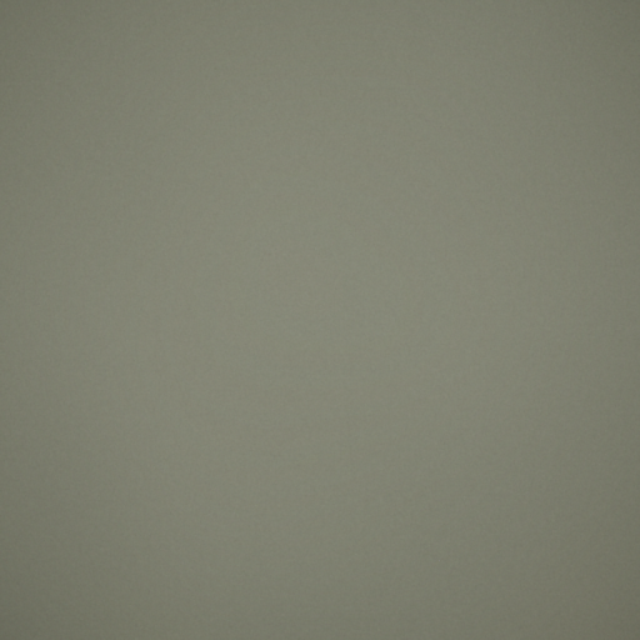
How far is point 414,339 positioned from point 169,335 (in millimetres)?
115

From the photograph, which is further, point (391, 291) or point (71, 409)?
point (71, 409)

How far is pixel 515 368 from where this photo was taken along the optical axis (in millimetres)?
904

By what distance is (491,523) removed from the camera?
92.7 cm

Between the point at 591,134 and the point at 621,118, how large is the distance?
14mm

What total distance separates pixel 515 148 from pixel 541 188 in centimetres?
1.8

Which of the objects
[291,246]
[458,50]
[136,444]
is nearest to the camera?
[458,50]

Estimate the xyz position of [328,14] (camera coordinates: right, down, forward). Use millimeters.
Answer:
(3, -119, 903)

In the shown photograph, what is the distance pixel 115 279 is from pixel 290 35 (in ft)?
0.46

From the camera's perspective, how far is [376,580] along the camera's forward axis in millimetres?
960

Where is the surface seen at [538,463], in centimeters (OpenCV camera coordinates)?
(8.6, 5.6, 91.0)

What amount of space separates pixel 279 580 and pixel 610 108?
259mm

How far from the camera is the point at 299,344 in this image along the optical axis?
94.8 centimetres

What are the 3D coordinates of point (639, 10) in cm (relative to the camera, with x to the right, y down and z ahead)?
(11.6, -11.3, 84.3)

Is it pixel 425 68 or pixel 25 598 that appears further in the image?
pixel 25 598

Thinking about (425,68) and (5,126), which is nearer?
(425,68)

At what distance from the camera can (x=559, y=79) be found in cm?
86.5

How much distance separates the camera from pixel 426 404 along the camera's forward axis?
0.93 meters

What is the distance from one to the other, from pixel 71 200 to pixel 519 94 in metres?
0.21

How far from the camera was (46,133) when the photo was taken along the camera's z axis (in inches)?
38.54

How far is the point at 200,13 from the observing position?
929 mm

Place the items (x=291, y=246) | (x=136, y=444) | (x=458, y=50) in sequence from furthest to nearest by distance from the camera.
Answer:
1. (x=136, y=444)
2. (x=291, y=246)
3. (x=458, y=50)

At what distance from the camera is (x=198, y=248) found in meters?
0.96
